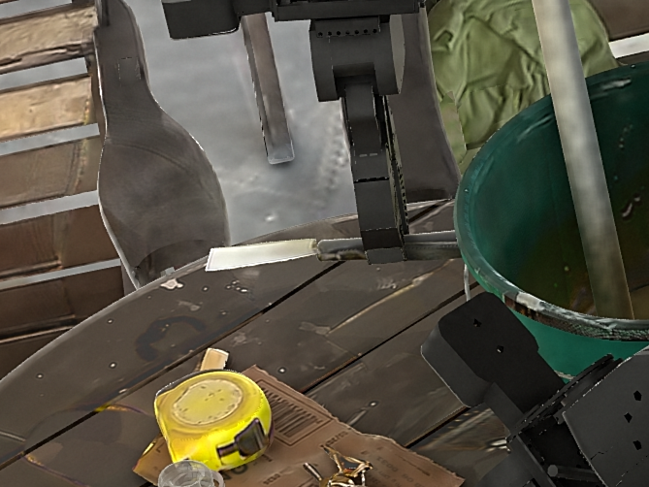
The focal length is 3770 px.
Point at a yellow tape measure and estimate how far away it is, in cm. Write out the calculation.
Position in the image: (243, 430)
Endpoints: (165, 437), (267, 400)
Size in the image = √((267 - 165)² + (437 - 400)²) = 109 px
Actual size ≈ 7.5 cm
Distance from the camera = focal length · actual size / size in the image = 3770 · 7.5 / 109 = 259.4 cm
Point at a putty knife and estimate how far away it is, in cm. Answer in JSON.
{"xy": [298, 247], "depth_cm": 261.1}
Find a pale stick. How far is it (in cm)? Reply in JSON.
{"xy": [567, 79], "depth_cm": 238.8}
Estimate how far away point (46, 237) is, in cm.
334.8
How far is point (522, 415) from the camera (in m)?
2.084
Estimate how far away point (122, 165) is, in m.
3.118
